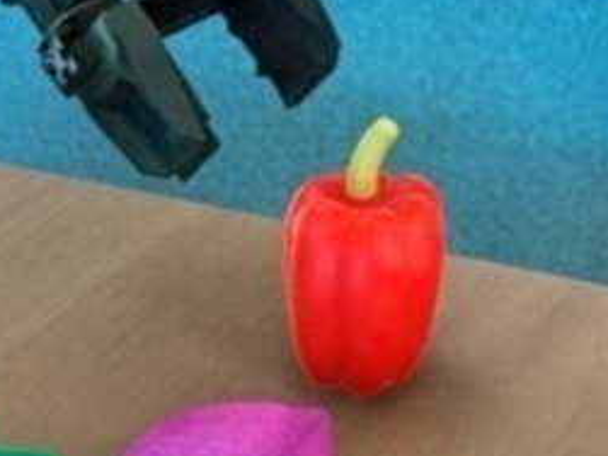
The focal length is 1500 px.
Input: Can you tell how much farther the camera is from the spot at column 37, row 263 than from the red bell pepper toy at column 383, row 285?
Output: About 10.4 centimetres.
Input: camera to the spot at column 3, row 357 distance pls
Output: About 45.6 centimetres.
Input: I want to know how far the spot at column 35, row 13 is from the red bell pepper toy at column 383, row 285.
Output: About 12.0 centimetres.
Input: Say how far the spot at column 3, row 357 is from the spot at column 400, row 326.
Output: About 12.7 centimetres.
Input: Along the viewing direction, how far away is the spot at column 148, row 93?
Output: About 40.2 centimetres.
Input: Camera distance of the spot at column 56, row 408?
Output: About 42.9 centimetres.
Input: What's the distance from my viewpoint to the spot at column 37, row 15?
Output: About 40.6 centimetres.
